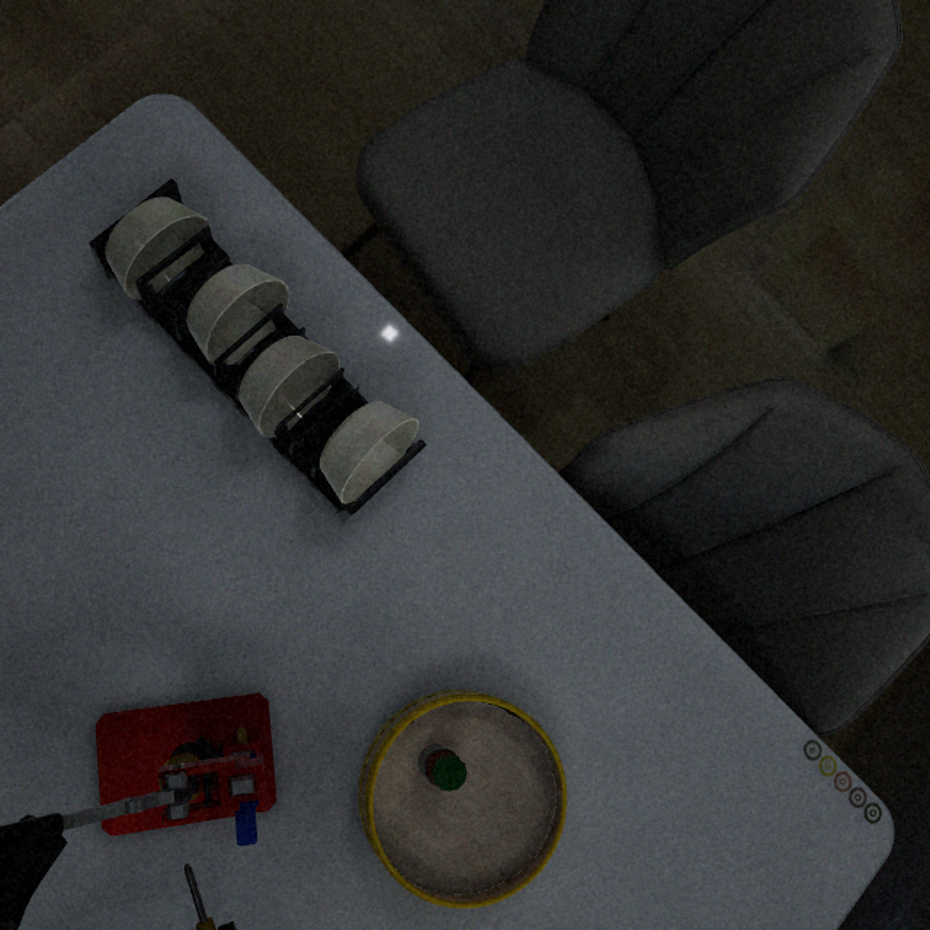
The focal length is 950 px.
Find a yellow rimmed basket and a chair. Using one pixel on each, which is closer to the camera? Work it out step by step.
Yellow rimmed basket: at (366, 802), depth ≈ 95.8 cm
Chair: at (547, 132), depth ≈ 148.9 cm
Comparison: 95.8 < 148.9
Closer to the camera: yellow rimmed basket
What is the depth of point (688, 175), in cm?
143.1
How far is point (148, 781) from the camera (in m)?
0.961
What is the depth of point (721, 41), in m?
1.333
